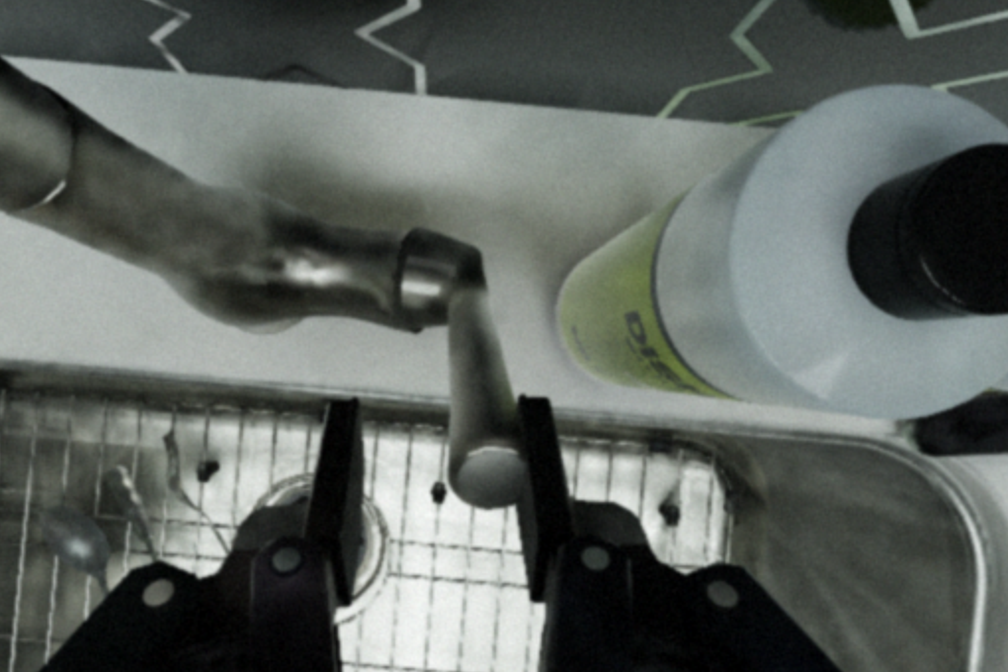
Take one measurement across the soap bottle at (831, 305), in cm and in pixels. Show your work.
Real size ≈ 5.8 cm
Opposite edges: (734, 158), (906, 418)
Apparent size = √((906 - 734)² + (418 - 158)²) = 312 px
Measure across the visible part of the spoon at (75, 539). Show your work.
Real size ≈ 6.5 cm
Opposite edges: (45, 509), (106, 569)
Apparent size = √((106 - 45)² + (569 - 509)²) = 86 px
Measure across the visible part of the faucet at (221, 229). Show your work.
Real size ≈ 4.5 cm
Opposite edges: (191, 306), (238, 188)
Apparent size = √((238 - 191)² + (306 - 188)²) = 127 px
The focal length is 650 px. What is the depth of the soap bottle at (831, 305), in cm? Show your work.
Depth = focal length × real size / apparent size = 650 × 5.8 / 312 = 12.1 cm
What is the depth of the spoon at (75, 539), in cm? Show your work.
Depth = focal length × real size / apparent size = 650 × 6.5 / 86 = 49.1 cm
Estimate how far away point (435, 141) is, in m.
0.290
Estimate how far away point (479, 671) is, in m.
0.540
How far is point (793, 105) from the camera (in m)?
0.266
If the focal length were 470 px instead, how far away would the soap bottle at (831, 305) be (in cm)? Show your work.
Depth = focal length × real size / apparent size = 470 × 5.8 / 312 = 8.7 cm
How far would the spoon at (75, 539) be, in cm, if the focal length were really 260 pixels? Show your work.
Depth = focal length × real size / apparent size = 260 × 6.5 / 86 = 19.7 cm
